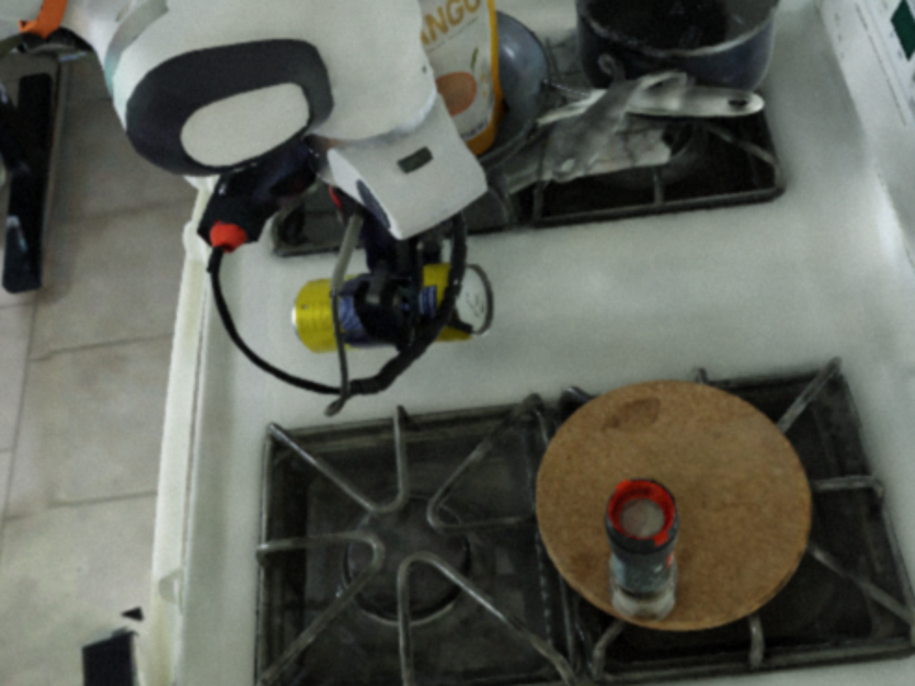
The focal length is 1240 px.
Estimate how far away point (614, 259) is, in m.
1.013
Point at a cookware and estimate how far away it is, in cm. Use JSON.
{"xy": [677, 10], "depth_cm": 99.0}
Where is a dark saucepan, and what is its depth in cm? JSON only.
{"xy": [631, 73], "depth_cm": 99.9}
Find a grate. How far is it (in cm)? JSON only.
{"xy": [875, 592], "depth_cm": 78.2}
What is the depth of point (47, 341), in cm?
219.1
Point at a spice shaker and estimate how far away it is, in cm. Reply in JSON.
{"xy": [648, 599], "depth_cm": 74.6}
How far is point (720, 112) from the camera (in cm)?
95.1
